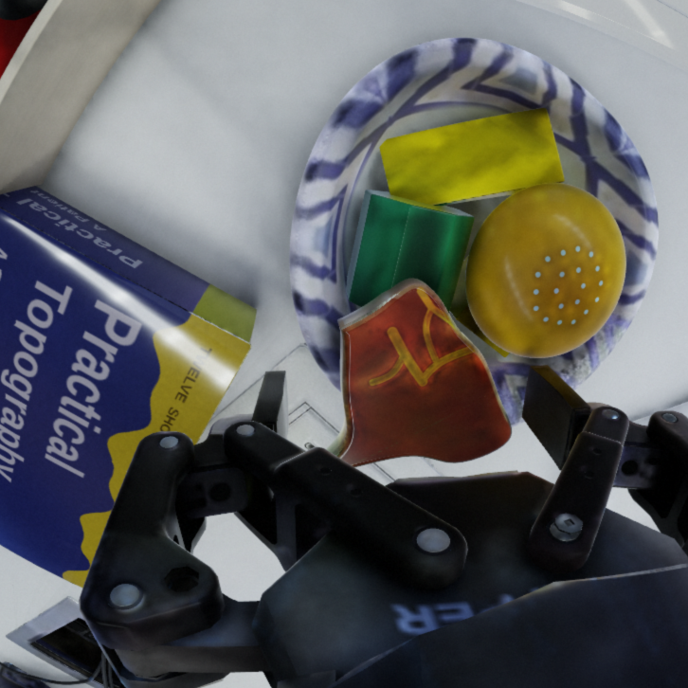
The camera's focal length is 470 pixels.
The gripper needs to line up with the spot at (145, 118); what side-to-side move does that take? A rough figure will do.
Left: 0.10 m.
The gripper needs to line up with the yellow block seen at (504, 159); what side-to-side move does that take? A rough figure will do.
Right: 0.03 m.
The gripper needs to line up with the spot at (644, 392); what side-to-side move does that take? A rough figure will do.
Right: 0.16 m.
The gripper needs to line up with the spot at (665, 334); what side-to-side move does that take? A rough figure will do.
Right: 0.16 m.
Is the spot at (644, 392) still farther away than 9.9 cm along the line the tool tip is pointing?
No.
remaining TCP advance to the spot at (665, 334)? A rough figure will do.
0.05 m.
